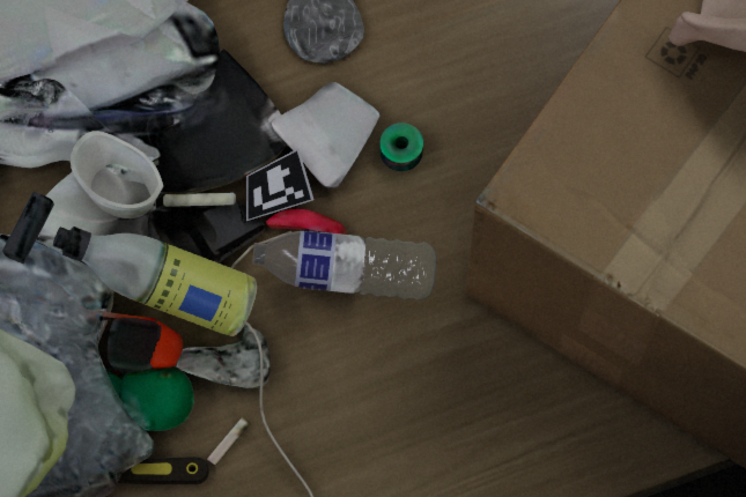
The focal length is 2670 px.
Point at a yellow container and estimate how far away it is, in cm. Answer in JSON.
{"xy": [223, 303], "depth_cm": 262.9}
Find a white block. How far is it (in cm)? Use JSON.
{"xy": [344, 127], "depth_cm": 274.6}
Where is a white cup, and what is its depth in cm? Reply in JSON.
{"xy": [103, 147], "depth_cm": 269.1}
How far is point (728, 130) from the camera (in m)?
2.479
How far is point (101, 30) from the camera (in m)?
2.743
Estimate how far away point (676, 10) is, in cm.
252.1
